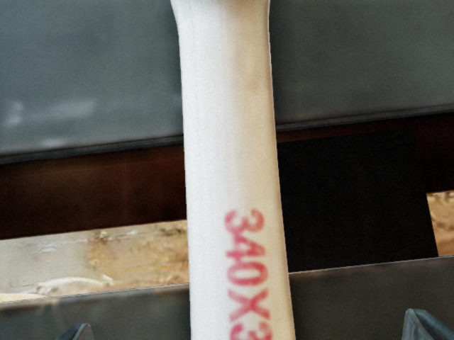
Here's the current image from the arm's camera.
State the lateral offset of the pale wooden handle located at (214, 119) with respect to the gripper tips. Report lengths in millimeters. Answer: 8mm to the left.
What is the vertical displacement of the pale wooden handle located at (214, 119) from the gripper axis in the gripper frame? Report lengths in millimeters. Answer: 27mm up.
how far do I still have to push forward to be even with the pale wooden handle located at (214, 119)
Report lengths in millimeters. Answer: 69mm.
